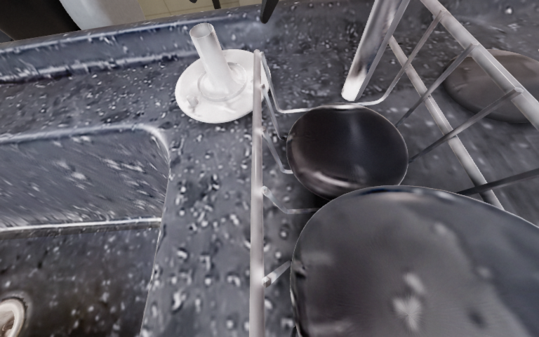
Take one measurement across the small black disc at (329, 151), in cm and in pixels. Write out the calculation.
Physical size ≈ 6.0 cm
Edge pixels: (287, 161), (402, 135)
Size in the image = sqrt((402 - 287)^2 + (161 - 135)^2) = 118 px
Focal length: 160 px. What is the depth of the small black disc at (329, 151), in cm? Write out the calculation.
Distance = focal length * physical size / size in the image = 160 * 6.0 / 118 = 8.1 cm
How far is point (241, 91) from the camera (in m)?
0.133
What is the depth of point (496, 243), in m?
0.040
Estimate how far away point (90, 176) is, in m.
0.173
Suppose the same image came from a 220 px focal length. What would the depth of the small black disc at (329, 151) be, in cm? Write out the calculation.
Distance = focal length * physical size / size in the image = 220 * 6.0 / 118 = 11.2 cm
